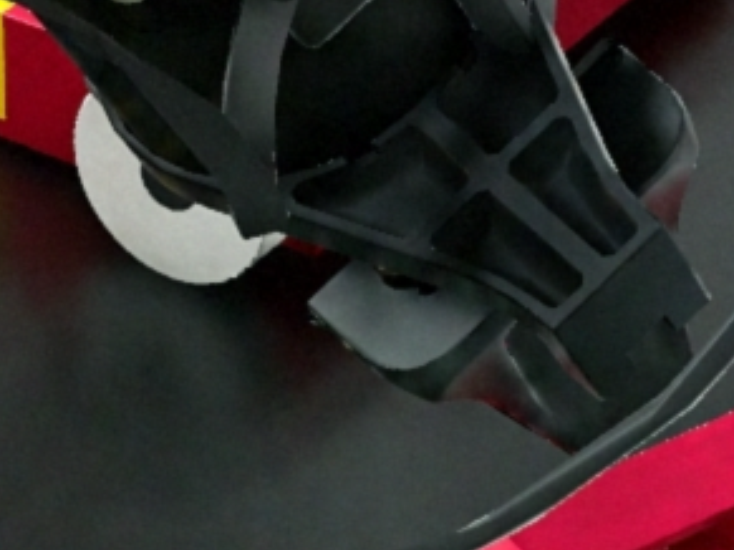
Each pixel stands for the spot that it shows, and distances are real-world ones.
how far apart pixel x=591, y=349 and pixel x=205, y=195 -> Close to 2.4 inches.
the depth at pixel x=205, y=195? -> About 21.2 inches from the camera.
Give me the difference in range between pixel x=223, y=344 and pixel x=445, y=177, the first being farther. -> Pixel x=223, y=344 is farther by 6.4 inches.
